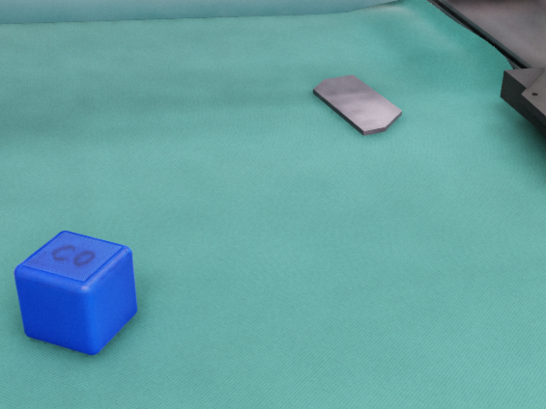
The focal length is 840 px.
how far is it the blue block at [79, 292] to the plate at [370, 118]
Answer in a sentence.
In the real scene, the blue block at [79, 292] and the plate at [370, 118] are separated by 31.0cm, point to point.
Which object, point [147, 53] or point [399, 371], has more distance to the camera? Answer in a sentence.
Of point [147, 53] and point [399, 371], the more remote from the camera is point [147, 53].
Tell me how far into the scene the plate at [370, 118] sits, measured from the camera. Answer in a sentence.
The distance from the camera to the plate at [370, 118] is 62.7cm.
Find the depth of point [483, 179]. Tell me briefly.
Point [483, 179] sits 55.4cm from the camera.
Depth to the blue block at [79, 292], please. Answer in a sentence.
The blue block at [79, 292] appears at a camera distance of 38.1cm.
